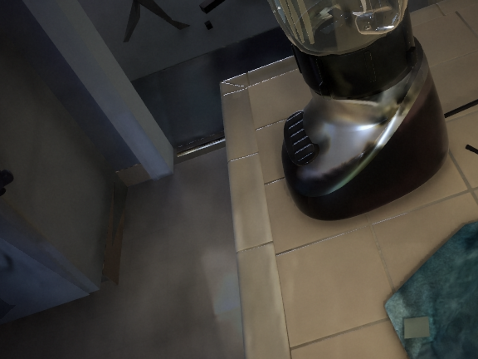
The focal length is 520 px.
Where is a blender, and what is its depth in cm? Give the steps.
Pixel: (328, 151)
Endpoints: (284, 177), (439, 100)
Span in pixels = √((439 - 284)² + (177 - 100)²) = 173 px
Actual span ≈ 18.0 cm
Distance = focal length · actual span / span in pixels = 520 · 18.0 / 173 = 54.1 cm
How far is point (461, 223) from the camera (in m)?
0.52
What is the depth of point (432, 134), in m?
0.53
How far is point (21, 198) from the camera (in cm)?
149.2
